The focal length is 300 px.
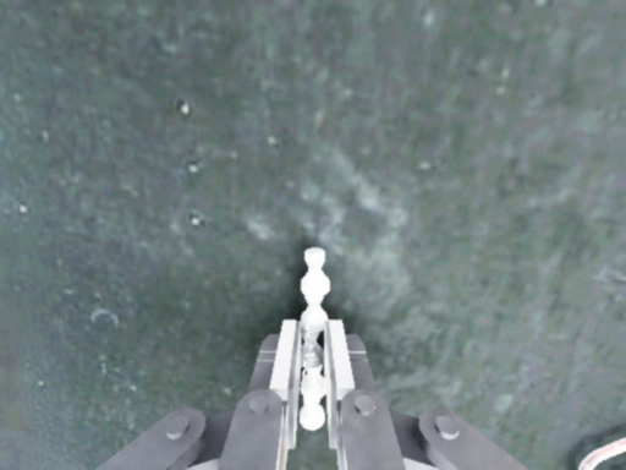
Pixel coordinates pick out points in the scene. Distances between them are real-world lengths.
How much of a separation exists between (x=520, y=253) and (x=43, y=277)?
19.8 cm

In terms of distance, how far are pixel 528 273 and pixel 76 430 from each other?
0.223 metres

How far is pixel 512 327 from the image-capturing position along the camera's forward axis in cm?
13.2

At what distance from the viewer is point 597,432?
14.9cm

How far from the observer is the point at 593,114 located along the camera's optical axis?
0.353 ft

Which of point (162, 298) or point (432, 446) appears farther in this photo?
point (162, 298)

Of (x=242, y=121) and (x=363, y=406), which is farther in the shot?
(x=242, y=121)

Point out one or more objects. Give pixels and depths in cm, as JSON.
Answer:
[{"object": "bulging rod", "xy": [308, 360], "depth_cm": 11.5}]

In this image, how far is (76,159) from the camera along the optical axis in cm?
11.1

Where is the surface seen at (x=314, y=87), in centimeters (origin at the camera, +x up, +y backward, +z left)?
(5.2, -10.4, -0.1)

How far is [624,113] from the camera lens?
10.8 centimetres

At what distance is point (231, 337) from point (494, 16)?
15.7 cm

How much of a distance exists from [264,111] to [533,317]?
0.142 meters

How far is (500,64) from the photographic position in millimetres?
103

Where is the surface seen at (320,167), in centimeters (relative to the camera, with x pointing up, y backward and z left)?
(2.6, -11.2, -0.3)

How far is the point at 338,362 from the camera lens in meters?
0.092

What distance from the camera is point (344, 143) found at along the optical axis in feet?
0.360

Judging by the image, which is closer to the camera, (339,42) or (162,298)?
(339,42)
